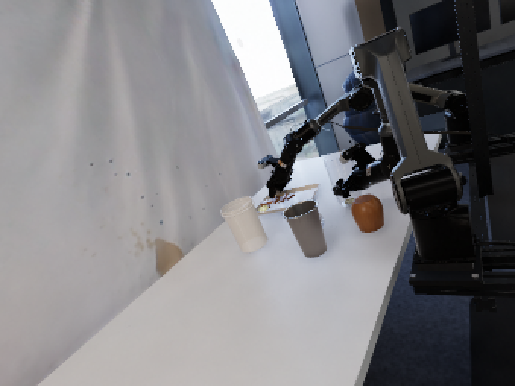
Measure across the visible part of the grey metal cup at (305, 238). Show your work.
Physical size ~ 14.3 cm
Endpoints: (298, 202), (310, 258)
Apparent size = sqrt((310 - 298)**2 + (258 - 202)**2) = 57 px
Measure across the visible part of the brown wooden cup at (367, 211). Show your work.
Physical size ~ 9.4 cm
Endpoints: (362, 194), (374, 230)
Apparent size = sqrt((374 - 362)**2 + (230 - 194)**2) = 38 px
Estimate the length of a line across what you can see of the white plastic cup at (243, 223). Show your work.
Physical size ~ 16.4 cm
Endpoints: (235, 200), (253, 250)
Apparent size = sqrt((253 - 235)**2 + (250 - 200)**2) = 53 px
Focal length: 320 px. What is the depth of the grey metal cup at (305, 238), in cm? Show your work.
Distance = focal length * physical size / apparent size = 320 * 14.3 / 57 = 80.3 cm
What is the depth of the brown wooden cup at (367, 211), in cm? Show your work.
Distance = focal length * physical size / apparent size = 320 * 9.4 / 38 = 79.2 cm
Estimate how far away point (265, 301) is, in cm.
69.6
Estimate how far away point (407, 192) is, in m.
0.514
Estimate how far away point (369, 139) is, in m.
2.271
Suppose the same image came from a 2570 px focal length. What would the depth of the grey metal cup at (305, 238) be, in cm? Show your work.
Distance = focal length * physical size / apparent size = 2570 * 14.3 / 57 = 644.8 cm
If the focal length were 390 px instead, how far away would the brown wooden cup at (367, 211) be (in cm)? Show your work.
Distance = focal length * physical size / apparent size = 390 * 9.4 / 38 = 96.5 cm
